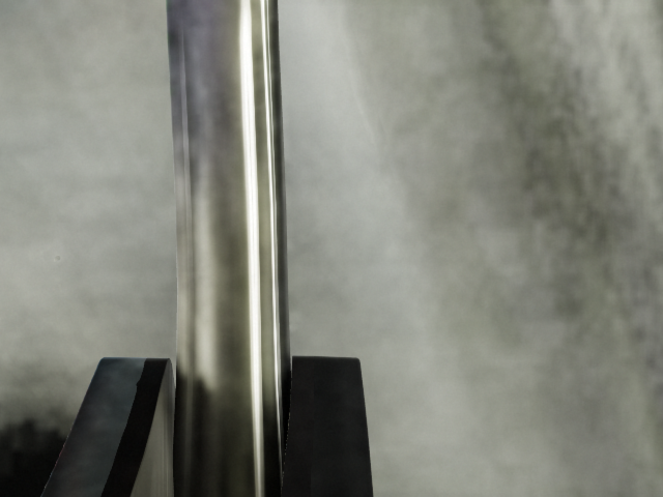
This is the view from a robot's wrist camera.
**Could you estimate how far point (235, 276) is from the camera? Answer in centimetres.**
7.7

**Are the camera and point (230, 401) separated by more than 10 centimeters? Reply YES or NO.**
NO

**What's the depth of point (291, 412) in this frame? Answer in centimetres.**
7.2

